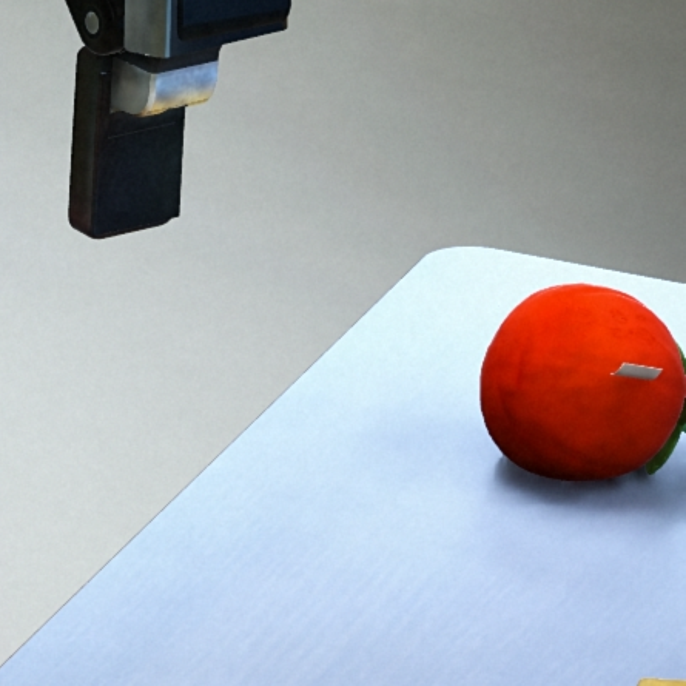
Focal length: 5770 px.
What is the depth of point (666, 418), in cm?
146.6
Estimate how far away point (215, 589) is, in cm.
141.1
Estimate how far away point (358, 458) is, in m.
1.490
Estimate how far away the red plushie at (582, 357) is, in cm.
148.6
